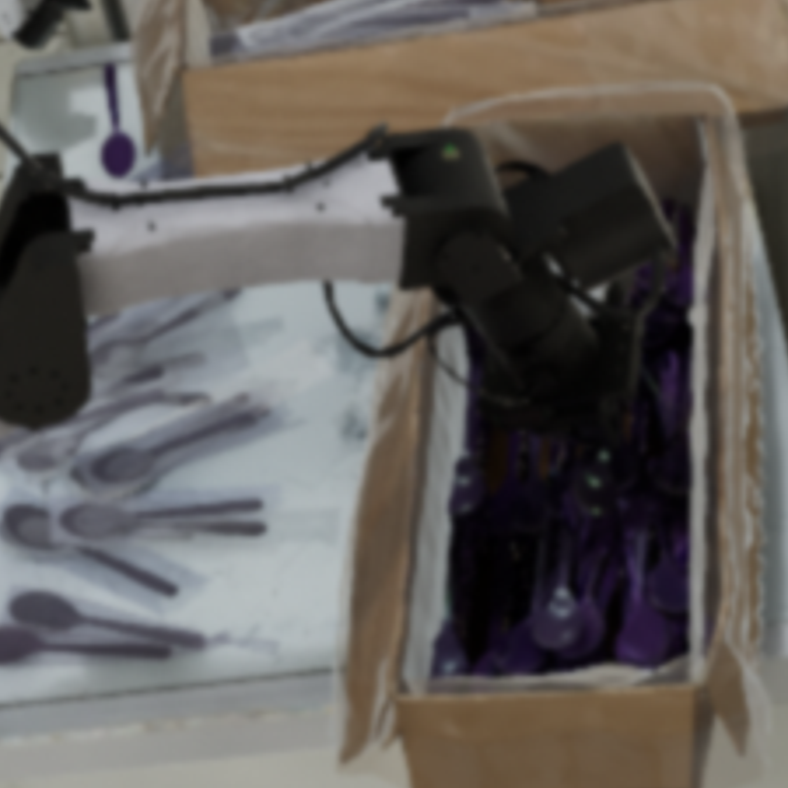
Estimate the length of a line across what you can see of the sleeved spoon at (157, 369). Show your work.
Real size ~ 11.2 cm
Endpoints: (105, 387), (241, 342)
Size in pixels = sqrt((241 - 105)**2 + (387 - 342)**2) = 143 px
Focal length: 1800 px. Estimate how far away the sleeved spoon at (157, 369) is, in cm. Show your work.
Depth = focal length * real size / size in pixels = 1800 * 11.2 / 143 = 141.0 cm
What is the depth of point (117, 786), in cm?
134.7
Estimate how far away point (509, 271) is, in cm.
101.0
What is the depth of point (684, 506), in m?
1.182
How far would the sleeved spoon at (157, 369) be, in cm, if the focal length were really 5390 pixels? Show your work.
Depth = focal length * real size / size in pixels = 5390 * 11.2 / 143 = 422.2 cm
